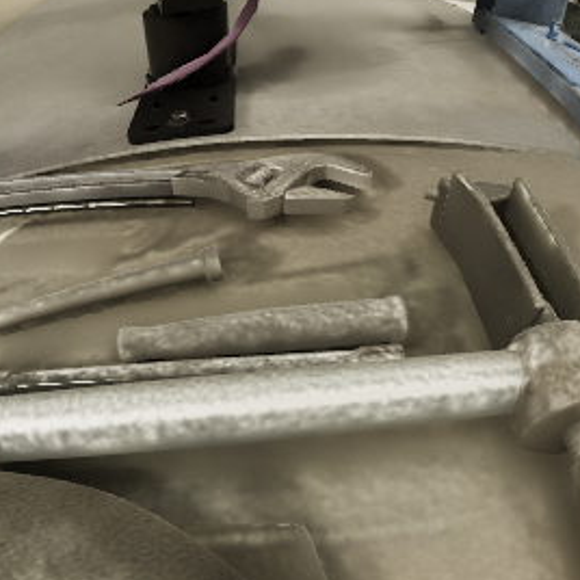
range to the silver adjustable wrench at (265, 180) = 0.263 metres.
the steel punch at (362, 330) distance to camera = 0.186 metres.
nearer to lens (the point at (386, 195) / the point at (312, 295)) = The point at (312, 295).
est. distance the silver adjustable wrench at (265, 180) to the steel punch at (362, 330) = 0.114 metres.
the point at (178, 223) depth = 0.256 metres.
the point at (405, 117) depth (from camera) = 0.335 metres.
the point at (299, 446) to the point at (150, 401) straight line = 0.054 metres.
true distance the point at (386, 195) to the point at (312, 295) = 0.088 metres.
